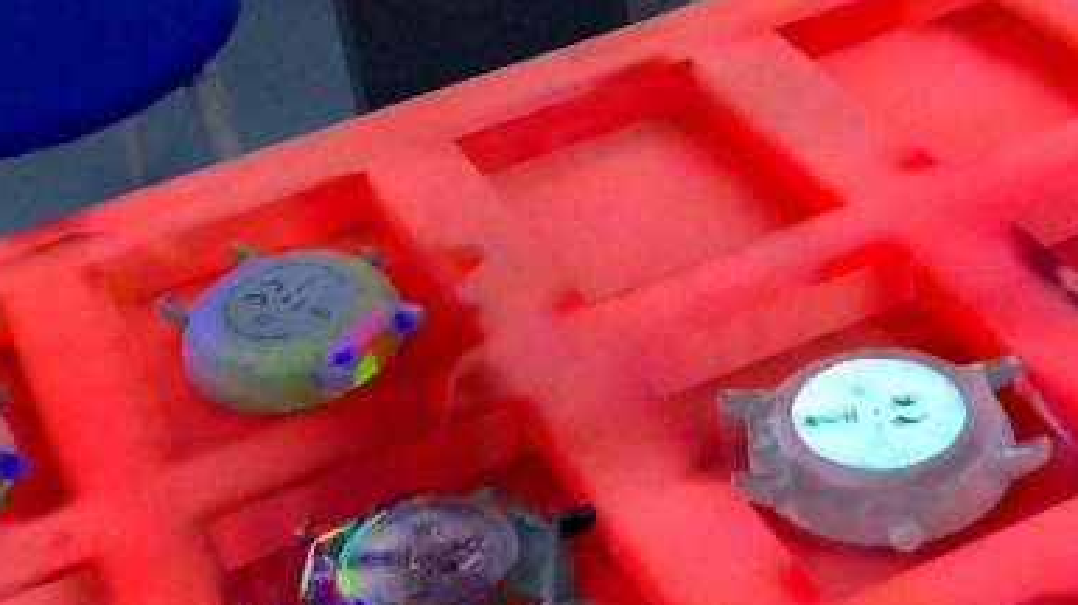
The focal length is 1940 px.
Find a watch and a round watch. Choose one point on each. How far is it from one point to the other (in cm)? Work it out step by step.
Watch: pixel (404, 589), depth ~ 29.9 cm
Round watch: pixel (231, 343), depth ~ 36.0 cm
Difference in the image plane ~ 4.7 cm
Depth difference = 36.0 - 29.9 = 6.1 cm
Distance = sqrt(difference in the image plane**2 + depth difference**2) = sqrt(4.7**2 + 6.1**2) = 7.7 cm
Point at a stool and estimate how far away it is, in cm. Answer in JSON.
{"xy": [152, 21], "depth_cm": 137.2}
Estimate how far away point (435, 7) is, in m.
0.766
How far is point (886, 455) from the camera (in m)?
0.307
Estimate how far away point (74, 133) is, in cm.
129.9
